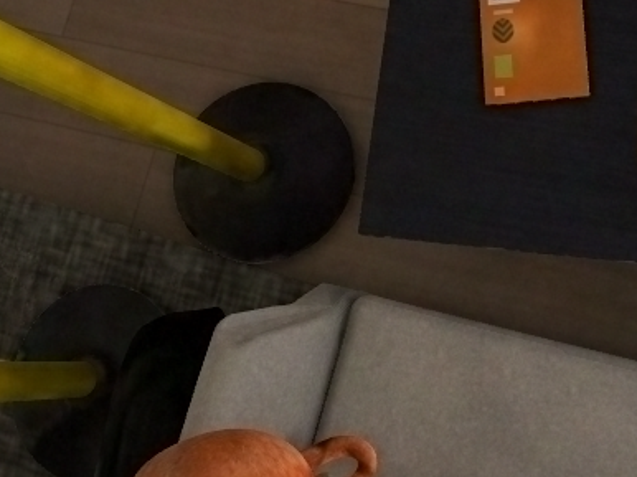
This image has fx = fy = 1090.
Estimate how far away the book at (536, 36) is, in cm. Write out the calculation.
Actual size: about 14.9 cm
Endpoints: (481, 41), (583, 32)
Size in pixels = sqrt((583 - 481)^2 + (41 - 32)^2) = 102 px
Depth = focal length * actual size / size in pixels = 1090 * 14.9 / 102 = 159.2 cm
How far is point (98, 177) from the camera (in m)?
2.14
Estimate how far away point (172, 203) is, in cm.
209.0
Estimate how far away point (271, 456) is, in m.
1.20
